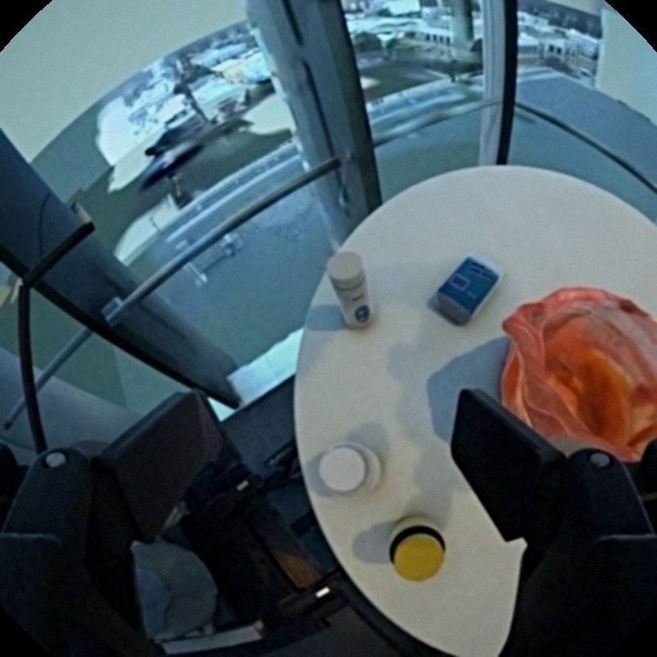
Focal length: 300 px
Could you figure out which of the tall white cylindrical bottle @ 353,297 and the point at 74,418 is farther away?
point at 74,418
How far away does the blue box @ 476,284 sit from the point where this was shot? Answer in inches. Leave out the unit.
14.2
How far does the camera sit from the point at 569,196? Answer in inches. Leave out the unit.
17.2
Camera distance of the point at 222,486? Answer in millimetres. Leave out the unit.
374
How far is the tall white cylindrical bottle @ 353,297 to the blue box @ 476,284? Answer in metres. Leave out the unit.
0.172
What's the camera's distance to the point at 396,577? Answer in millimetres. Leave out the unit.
247
